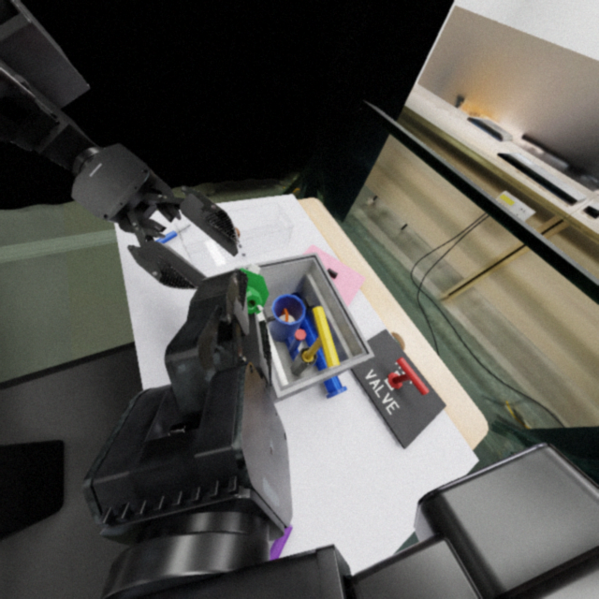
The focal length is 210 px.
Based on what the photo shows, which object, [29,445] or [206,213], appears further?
[29,445]

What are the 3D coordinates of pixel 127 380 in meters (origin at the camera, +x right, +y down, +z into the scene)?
(-0.499, 0.235, 0.610)

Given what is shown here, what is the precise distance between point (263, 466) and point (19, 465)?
0.67 m

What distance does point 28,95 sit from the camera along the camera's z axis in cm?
16.1

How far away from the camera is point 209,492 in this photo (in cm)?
6.9

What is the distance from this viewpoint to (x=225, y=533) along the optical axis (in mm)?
66

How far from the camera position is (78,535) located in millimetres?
453

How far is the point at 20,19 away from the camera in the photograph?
7.76 inches

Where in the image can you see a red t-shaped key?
(396, 381)

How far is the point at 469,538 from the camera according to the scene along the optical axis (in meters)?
0.05

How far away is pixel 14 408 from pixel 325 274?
850 millimetres

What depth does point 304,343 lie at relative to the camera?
0.44 m

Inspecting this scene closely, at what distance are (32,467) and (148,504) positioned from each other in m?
0.68

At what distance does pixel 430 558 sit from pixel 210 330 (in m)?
0.11

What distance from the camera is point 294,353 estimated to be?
1.317 feet

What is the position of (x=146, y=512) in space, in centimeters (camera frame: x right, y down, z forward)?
(-4.9, 6.8, 6.7)

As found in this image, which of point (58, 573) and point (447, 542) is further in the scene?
point (58, 573)

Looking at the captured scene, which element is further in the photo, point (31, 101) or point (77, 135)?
point (77, 135)
